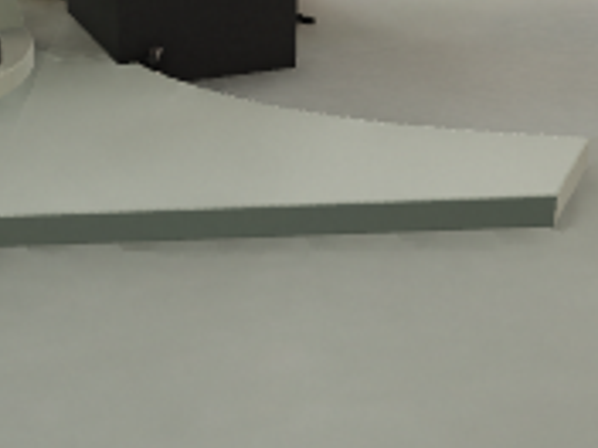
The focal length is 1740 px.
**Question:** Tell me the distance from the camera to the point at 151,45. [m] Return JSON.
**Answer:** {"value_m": 1.28}

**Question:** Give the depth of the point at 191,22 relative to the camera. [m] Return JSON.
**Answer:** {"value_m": 1.28}

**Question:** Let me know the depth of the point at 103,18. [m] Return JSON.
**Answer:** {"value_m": 1.29}

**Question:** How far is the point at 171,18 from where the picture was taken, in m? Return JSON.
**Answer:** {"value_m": 1.27}

